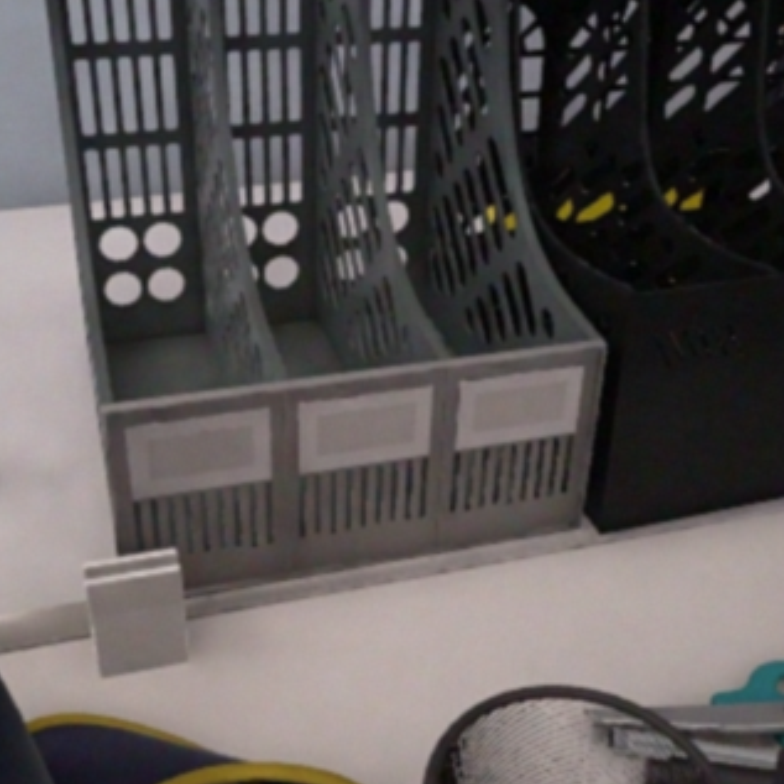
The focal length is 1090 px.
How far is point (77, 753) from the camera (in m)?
0.415
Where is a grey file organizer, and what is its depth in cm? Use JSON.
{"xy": [404, 461], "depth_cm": 51.5}
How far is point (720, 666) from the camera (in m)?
0.490
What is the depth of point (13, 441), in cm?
62.8
